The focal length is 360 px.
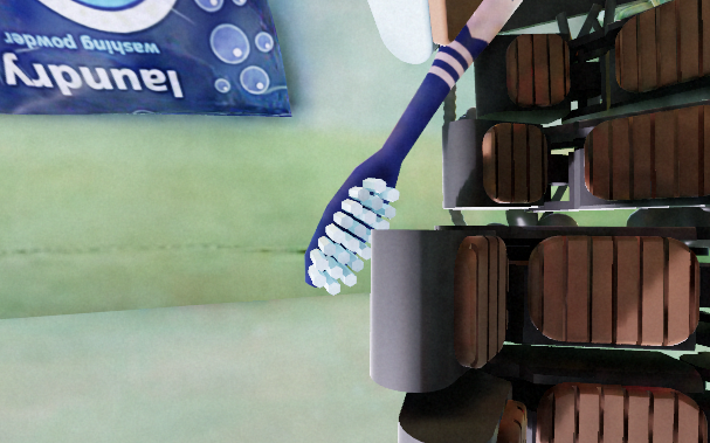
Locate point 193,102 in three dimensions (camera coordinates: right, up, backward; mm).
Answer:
(-98, 74, -235)

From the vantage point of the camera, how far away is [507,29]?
157 millimetres

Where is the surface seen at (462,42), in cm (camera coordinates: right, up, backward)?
(2.6, 4.2, -8.4)

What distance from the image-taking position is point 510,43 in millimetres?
89

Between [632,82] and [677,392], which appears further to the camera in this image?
[632,82]

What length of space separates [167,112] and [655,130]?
252 millimetres

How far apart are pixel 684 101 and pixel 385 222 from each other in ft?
0.262

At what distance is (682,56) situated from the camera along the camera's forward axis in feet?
0.241

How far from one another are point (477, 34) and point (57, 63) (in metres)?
0.230

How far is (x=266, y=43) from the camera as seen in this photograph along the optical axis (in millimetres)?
220

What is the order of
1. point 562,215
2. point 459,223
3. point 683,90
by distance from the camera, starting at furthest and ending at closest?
1. point 459,223
2. point 562,215
3. point 683,90

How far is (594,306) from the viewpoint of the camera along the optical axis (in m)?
0.056

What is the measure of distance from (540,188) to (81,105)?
0.849 ft

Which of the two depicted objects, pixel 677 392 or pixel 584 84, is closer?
pixel 677 392

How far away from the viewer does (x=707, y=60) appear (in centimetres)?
7.0

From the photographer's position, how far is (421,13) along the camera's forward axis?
0.067 m

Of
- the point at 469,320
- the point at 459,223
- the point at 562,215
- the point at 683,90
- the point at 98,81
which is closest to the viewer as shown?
the point at 469,320

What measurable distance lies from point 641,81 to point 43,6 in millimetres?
257

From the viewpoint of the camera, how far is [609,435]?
0.053m

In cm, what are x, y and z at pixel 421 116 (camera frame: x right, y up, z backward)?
(1.6, 2.5, -8.6)

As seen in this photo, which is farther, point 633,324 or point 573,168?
point 573,168

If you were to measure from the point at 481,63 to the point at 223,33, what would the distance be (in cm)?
16.7

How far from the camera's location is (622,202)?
0.075 meters
